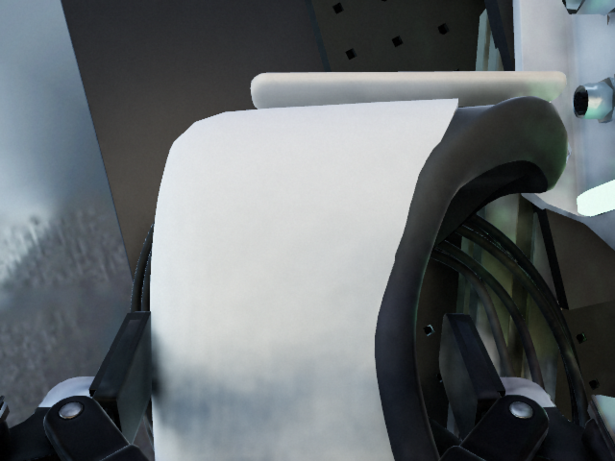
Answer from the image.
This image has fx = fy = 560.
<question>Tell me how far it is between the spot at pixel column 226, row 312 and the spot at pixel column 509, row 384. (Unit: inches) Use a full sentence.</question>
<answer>From the spot at pixel column 226, row 312 to the spot at pixel column 509, row 384 it is 2.9 in.</answer>
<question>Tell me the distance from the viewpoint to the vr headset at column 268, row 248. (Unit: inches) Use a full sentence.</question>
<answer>From the lens, the vr headset at column 268, row 248 is about 6.1 in away.</answer>
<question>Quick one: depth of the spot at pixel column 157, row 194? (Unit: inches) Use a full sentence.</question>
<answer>The range from the camera to the spot at pixel column 157, row 194 is 12.2 in.</answer>
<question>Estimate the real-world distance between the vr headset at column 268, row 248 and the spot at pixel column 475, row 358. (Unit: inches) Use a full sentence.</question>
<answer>Taking depth into account, the vr headset at column 268, row 248 and the spot at pixel column 475, row 358 are 2.4 in apart.</answer>
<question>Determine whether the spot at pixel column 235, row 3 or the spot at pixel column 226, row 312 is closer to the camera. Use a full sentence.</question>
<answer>Between the spot at pixel column 235, row 3 and the spot at pixel column 226, row 312, the lens is nearest to the spot at pixel column 226, row 312.</answer>
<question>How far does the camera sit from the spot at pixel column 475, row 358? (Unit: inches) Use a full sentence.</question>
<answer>The picture puts the spot at pixel column 475, row 358 at a depth of 5.7 in.</answer>
